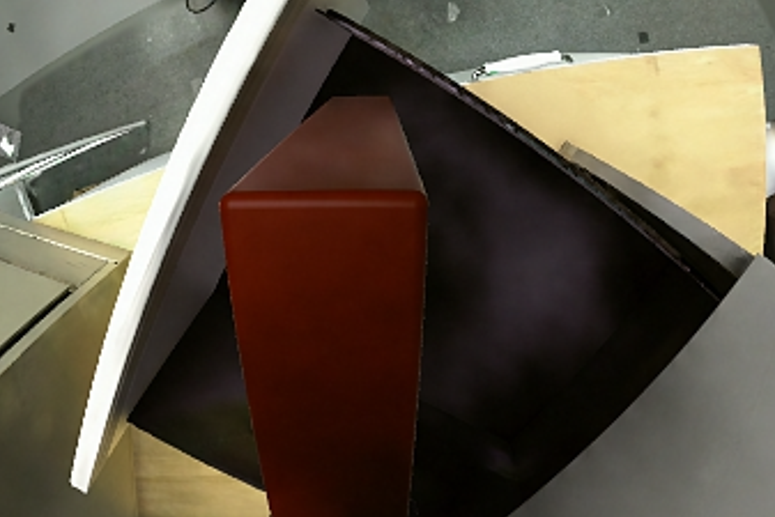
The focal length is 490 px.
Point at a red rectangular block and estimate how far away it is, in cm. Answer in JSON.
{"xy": [341, 279], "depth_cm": 9.4}
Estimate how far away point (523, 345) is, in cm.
54.2
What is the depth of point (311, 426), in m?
0.110
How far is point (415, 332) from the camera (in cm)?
9.9
